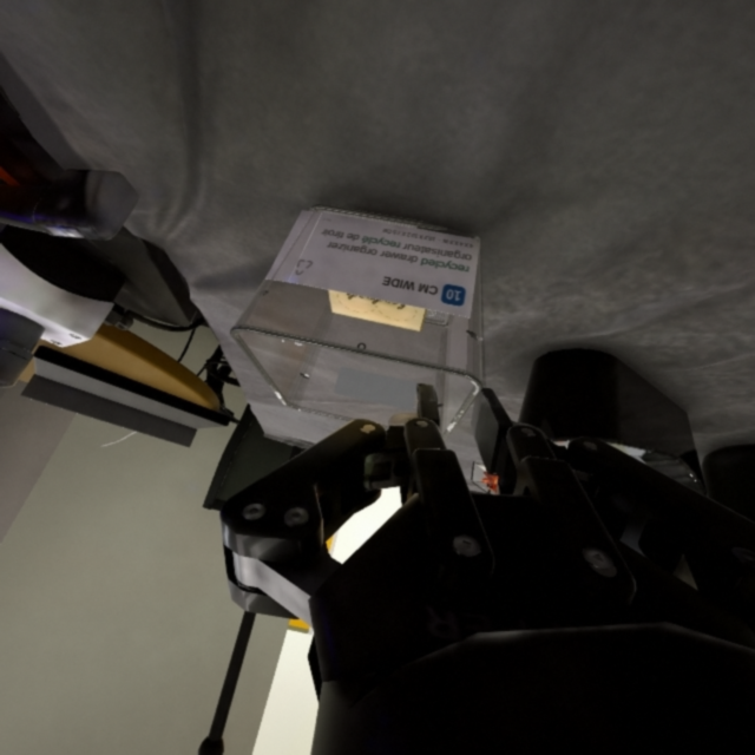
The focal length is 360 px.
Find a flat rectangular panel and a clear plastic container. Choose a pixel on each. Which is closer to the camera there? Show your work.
Flat rectangular panel: pixel (72, 392), depth ≈ 82.6 cm
Clear plastic container: pixel (375, 287), depth ≈ 14.6 cm
Depths: 14.6 < 82.6
Closer to the camera: clear plastic container
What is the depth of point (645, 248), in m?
0.157
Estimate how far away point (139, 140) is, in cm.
15.2
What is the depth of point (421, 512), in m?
0.087
